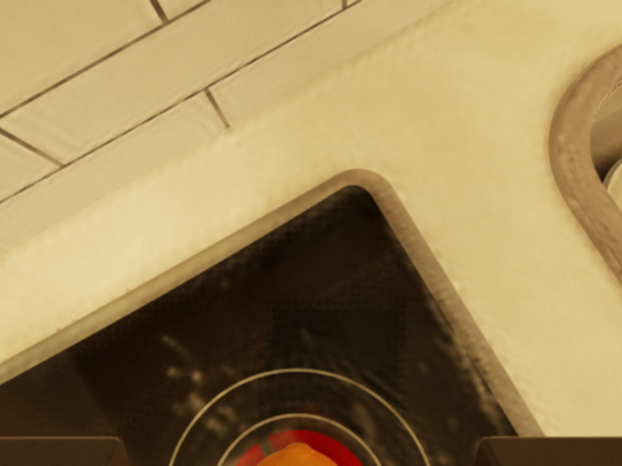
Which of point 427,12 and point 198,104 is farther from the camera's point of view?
point 427,12

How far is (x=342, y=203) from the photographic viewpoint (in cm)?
18.8

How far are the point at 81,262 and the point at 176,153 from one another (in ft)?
0.174

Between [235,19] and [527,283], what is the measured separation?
0.128m

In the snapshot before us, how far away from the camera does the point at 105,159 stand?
0.172m

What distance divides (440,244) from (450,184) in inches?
0.86

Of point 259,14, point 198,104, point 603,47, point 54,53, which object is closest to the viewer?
point 54,53

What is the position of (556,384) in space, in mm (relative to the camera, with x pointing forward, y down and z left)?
(180, 51, -82)

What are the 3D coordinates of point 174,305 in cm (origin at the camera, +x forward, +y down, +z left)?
(18.6, 2.5, 4.8)

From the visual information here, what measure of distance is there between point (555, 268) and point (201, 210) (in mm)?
127

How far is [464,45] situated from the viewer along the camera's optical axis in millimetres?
199

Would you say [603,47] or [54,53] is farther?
[603,47]

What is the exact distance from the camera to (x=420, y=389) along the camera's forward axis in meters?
0.177

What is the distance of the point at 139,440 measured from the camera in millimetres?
179

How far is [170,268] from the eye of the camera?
0.190m

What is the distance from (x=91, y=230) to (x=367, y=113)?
11.1 cm

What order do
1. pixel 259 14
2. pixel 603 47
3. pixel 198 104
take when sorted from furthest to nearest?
pixel 603 47
pixel 198 104
pixel 259 14

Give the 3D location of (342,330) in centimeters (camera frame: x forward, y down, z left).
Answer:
(18.2, 3.3, -1.1)

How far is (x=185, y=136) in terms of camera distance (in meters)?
0.187

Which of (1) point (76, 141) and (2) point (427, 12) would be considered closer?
(1) point (76, 141)

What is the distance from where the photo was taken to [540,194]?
19.0 cm

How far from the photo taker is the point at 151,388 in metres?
0.182

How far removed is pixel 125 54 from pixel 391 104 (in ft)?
0.331
